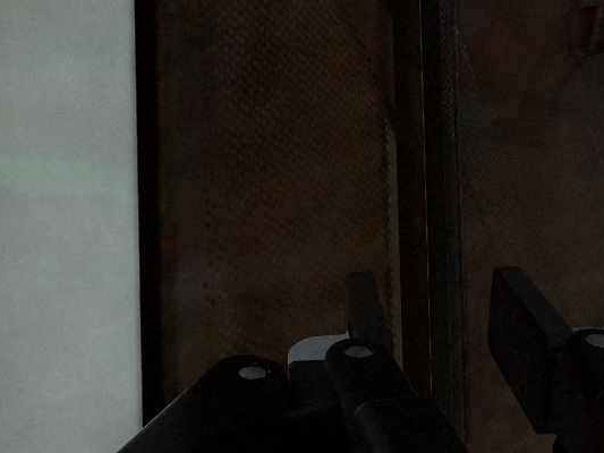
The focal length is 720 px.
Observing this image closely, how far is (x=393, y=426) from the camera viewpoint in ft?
0.318

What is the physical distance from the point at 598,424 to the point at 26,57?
114mm

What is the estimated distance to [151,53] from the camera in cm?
16.6

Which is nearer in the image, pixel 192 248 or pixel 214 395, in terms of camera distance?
pixel 214 395

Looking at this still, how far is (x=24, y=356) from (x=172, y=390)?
47 mm

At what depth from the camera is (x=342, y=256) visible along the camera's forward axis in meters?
0.221

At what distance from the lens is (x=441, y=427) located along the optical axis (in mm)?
96

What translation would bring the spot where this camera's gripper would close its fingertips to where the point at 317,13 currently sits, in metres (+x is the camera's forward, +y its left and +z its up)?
(0.044, 0.025, 0.083)

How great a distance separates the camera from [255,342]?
190 mm

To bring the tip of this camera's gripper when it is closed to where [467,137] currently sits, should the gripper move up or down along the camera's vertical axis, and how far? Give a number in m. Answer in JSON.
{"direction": "up", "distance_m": 0.055}

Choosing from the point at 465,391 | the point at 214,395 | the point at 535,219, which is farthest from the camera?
the point at 535,219

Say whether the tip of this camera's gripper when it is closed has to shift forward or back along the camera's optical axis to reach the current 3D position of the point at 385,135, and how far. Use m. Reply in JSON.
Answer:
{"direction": "forward", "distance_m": 0.071}

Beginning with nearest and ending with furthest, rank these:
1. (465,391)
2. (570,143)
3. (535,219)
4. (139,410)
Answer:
1. (139,410)
2. (465,391)
3. (535,219)
4. (570,143)

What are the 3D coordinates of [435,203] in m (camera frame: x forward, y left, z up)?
(0.189, -0.035, 0.006)

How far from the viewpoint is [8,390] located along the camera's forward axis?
4.92 inches

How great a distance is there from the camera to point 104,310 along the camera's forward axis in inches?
5.55

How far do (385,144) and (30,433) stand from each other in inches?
5.99

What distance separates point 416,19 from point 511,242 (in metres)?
0.156

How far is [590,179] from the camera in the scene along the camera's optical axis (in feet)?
1.325

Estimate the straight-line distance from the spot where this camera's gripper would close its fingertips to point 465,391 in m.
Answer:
0.124

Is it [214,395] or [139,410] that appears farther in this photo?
[139,410]

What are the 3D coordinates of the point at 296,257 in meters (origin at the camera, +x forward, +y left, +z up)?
(0.204, 0.002, -0.009)

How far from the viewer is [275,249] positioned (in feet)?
0.647

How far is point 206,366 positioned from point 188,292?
19mm

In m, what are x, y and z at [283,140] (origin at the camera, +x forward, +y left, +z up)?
(0.201, 0.005, 0.024)

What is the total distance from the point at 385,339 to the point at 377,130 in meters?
0.118
